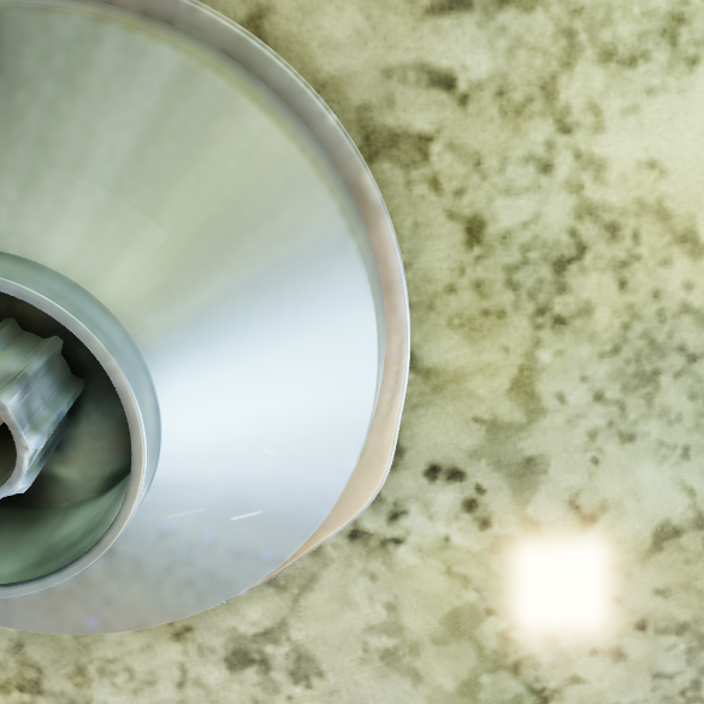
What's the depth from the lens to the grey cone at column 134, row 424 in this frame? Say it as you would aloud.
one hundred seventy-five millimetres

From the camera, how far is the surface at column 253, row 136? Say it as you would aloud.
two hundred millimetres

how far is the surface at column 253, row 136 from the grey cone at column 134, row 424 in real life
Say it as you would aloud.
fifty-seven millimetres

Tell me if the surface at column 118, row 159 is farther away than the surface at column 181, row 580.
no

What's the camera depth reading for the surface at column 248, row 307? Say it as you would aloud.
one hundred ninety-six millimetres

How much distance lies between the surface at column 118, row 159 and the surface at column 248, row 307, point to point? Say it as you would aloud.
thirty-two millimetres

